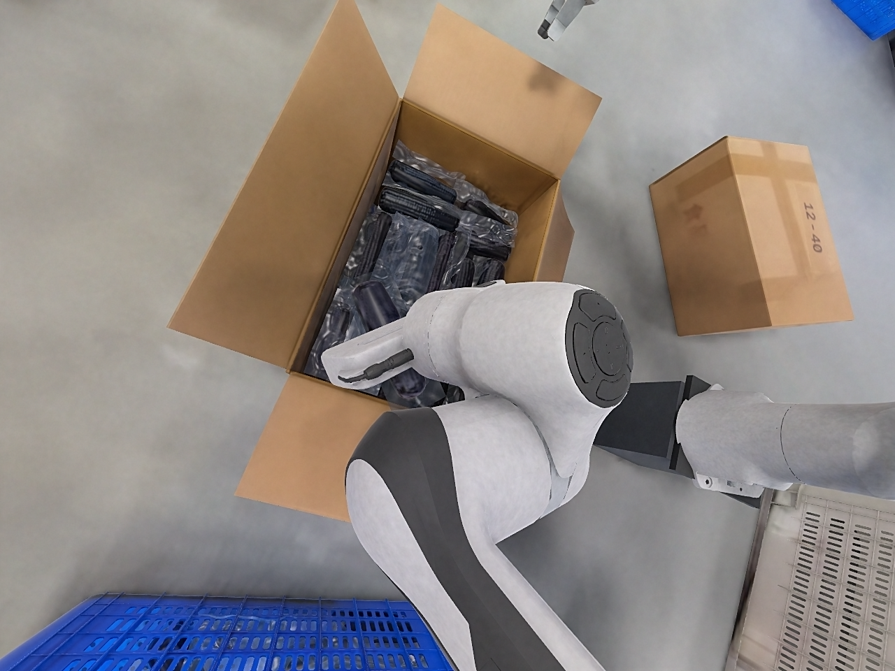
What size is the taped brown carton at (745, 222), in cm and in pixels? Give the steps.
Physical size ≈ 43.2 cm
Edges: (728, 135), (766, 329)
Size in the image = sqrt((766 - 728)^2 + (329 - 135)^2) = 198 px
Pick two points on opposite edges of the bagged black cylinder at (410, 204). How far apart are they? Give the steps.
Physical size ≈ 14.6 cm
Edges: (381, 190), (455, 228)
Size in the image = sqrt((455 - 381)^2 + (228 - 190)^2) = 83 px
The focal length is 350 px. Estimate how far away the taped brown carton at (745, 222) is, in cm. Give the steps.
Distance from the camera = focal length * physical size / size in the image = 350 * 43.2 / 198 = 76.4 cm
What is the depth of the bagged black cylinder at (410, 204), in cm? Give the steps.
Distance from the camera = focal length * physical size / size in the image = 350 * 14.6 / 83 = 61.6 cm
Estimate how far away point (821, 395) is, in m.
1.04
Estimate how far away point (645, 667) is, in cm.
71.7
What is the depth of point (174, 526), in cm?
51.6
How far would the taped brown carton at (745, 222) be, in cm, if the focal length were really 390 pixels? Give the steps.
Distance from the camera = focal length * physical size / size in the image = 390 * 43.2 / 198 = 85.1 cm
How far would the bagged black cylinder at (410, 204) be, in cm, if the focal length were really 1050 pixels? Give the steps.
Distance from the camera = focal length * physical size / size in the image = 1050 * 14.6 / 83 = 184.7 cm
